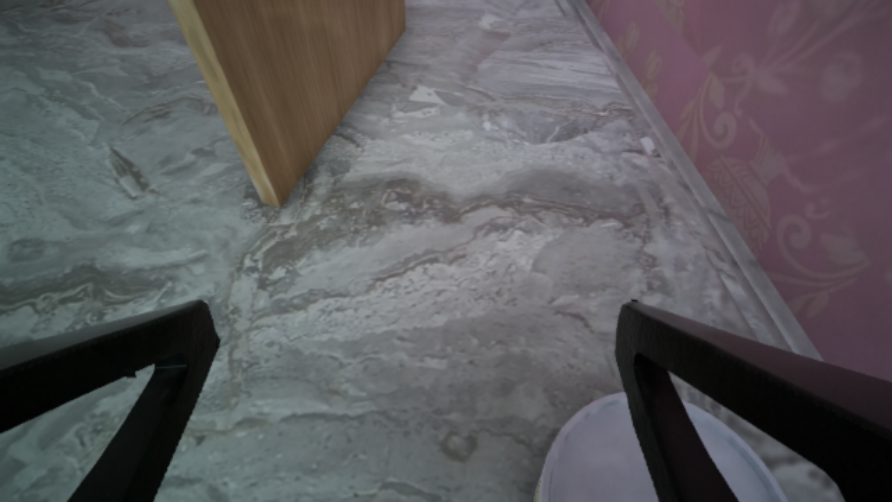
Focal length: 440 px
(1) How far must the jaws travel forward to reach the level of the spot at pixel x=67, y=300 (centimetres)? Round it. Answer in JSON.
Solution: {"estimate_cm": 9}
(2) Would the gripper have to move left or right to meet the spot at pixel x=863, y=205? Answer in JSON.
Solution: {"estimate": "right"}
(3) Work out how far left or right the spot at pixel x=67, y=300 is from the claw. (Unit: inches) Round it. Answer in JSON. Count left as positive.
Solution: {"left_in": 7}
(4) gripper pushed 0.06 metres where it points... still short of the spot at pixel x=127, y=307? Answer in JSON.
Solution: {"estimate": true}
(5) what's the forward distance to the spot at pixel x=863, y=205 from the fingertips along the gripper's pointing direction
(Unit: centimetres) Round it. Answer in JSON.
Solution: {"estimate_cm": 13}
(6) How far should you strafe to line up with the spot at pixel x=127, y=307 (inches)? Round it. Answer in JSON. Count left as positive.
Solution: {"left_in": 6}
